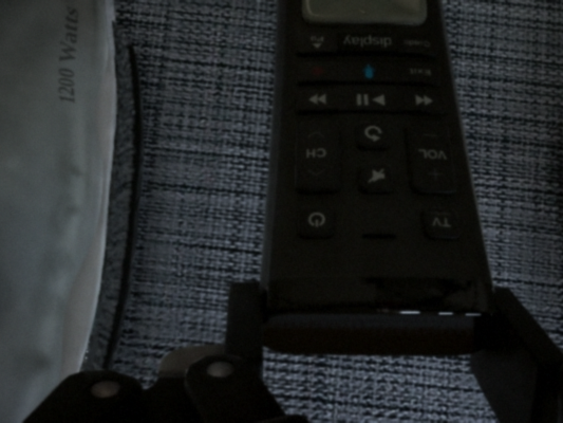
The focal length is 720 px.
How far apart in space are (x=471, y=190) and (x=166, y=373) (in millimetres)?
79

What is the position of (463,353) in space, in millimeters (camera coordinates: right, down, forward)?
(41, 32, 162)

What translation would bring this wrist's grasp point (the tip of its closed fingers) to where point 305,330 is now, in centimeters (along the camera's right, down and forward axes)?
(-1.5, 0.1, -1.6)

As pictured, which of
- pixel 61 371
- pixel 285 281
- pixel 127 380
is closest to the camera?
pixel 127 380

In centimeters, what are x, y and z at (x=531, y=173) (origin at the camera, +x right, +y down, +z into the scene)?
(9.0, -1.3, 25.7)

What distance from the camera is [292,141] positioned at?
0.17 metres

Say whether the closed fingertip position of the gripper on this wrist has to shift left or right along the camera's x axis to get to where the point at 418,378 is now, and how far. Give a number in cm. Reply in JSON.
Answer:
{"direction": "right", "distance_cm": 2.7}

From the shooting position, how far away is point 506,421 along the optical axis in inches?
5.75

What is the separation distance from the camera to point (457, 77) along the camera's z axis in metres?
0.26

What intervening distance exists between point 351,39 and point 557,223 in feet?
0.38

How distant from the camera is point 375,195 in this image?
159 mm

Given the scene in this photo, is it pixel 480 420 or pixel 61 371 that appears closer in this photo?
pixel 61 371

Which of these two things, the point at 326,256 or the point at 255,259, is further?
the point at 255,259

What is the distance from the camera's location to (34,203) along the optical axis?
0.20 m

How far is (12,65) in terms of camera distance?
0.21 meters

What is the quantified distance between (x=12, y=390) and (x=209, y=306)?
0.07 metres

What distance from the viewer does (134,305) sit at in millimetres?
245

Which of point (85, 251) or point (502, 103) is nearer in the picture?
point (85, 251)

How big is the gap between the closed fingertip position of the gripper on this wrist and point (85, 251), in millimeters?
90

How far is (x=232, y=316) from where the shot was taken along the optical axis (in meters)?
0.14

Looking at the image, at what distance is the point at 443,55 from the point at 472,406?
0.12 metres

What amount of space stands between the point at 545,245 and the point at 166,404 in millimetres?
175

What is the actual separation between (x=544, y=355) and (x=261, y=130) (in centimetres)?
14.5

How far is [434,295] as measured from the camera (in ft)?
0.48

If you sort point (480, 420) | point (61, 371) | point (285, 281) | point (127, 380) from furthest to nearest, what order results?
point (480, 420), point (61, 371), point (285, 281), point (127, 380)

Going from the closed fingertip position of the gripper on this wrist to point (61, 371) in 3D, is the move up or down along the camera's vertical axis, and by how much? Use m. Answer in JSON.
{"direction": "down", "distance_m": 0.021}

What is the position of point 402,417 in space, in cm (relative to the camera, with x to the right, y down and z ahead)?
(4.1, 6.9, 24.2)
